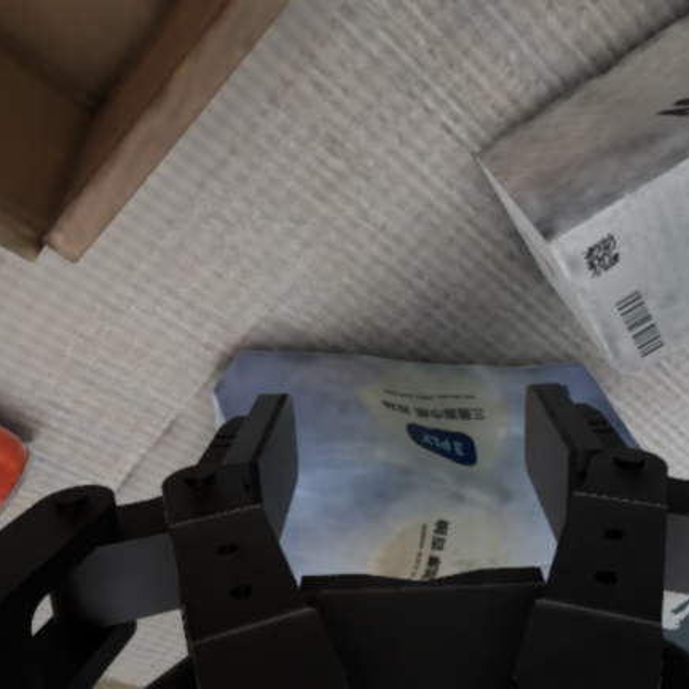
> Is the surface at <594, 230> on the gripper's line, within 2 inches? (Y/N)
N
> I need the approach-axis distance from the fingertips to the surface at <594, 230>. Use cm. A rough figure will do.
Still 11 centimeters.
